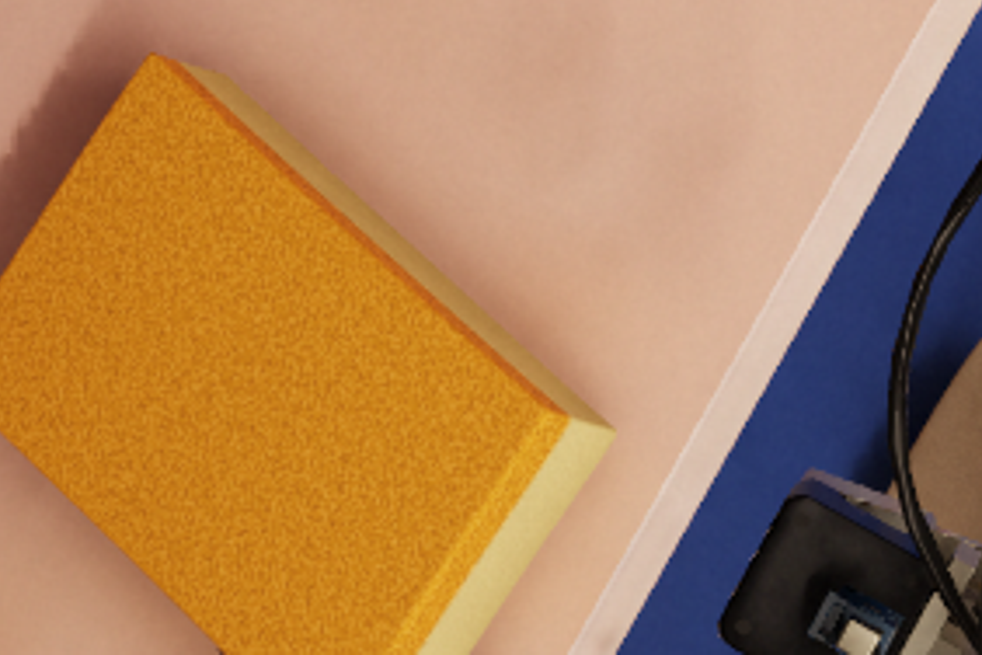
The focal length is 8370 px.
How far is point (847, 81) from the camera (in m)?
1.381
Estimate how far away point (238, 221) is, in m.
1.426
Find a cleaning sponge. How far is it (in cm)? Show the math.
Pixel: (412, 479)
Edges: (125, 555), (409, 244)
Apparent size = √((409 - 125)² + (555 - 244)²) = 421 px
Actual size ≈ 7.2 cm
Distance = focal length × actual size / apparent size = 8370 × 7.2 / 421 = 143.1 cm
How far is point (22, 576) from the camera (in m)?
1.460
